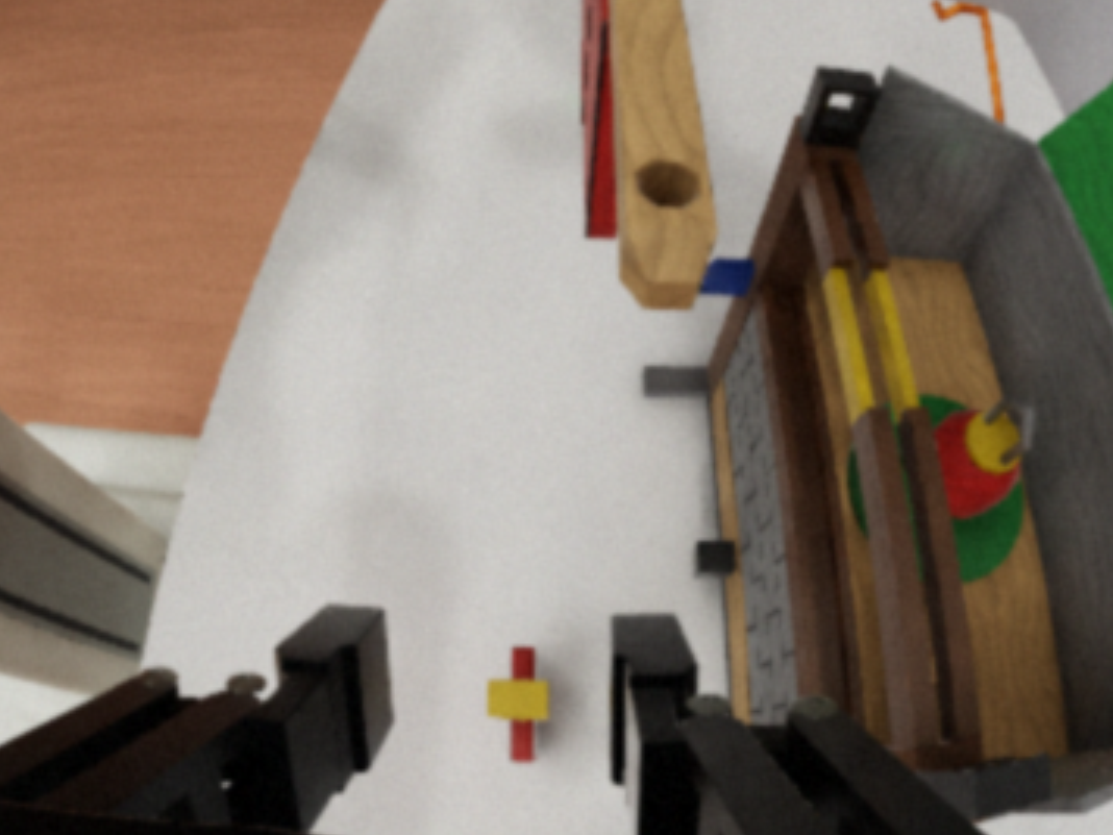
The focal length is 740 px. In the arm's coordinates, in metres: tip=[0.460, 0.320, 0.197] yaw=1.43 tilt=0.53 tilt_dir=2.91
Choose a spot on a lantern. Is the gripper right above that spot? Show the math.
Lantern: pixel (980, 476)
Where the gripper would land: (532, 721)
Error right in the image ≈ 0.135 m
Error up in the image ≈ 0.061 m
Image right, in the arm's axes = (cos(yaw), sin(yaw)) = (cos(1.43), sin(1.43)) = (0.140, 0.990)
Image up, in the arm's axes = (-sin(yaw), cos(yaw)) = (-0.990, 0.140)
Move = error right × image right + error up × image up = 0.135 × (0.140, 0.990) + 0.061 × (-0.990, 0.140) = (-0.041, 0.142) m
Target = tip + move = (0.460, 0.320) + (-0.041, 0.142) = (0.419, 0.462) m
Length of the move = √((-0.041)² + 0.142²) = 0.148 m
Lined up (within 0.02 m)? 0.148 ≥ 0.02, so no
